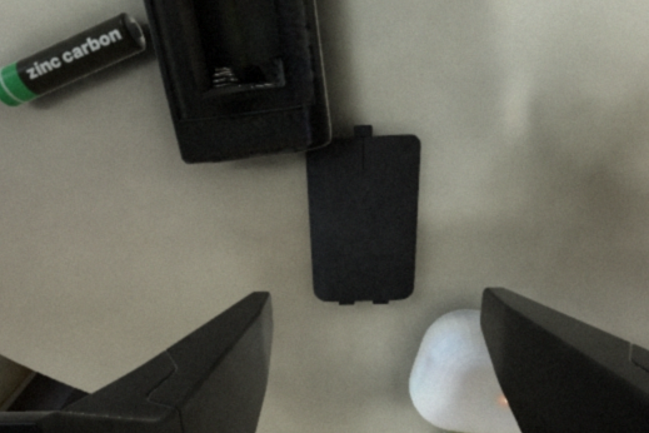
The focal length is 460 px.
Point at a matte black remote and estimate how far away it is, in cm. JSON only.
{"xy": [229, 75], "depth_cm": 12.4}
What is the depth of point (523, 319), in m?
0.086
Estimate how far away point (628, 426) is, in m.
0.061
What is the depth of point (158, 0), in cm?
11.0
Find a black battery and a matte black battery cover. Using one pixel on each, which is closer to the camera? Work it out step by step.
Black battery: pixel (108, 39), depth: about 12.1 cm
Matte black battery cover: pixel (345, 228), depth: about 15.0 cm
Compare the depths: 12.1 < 15.0
Closer: black battery
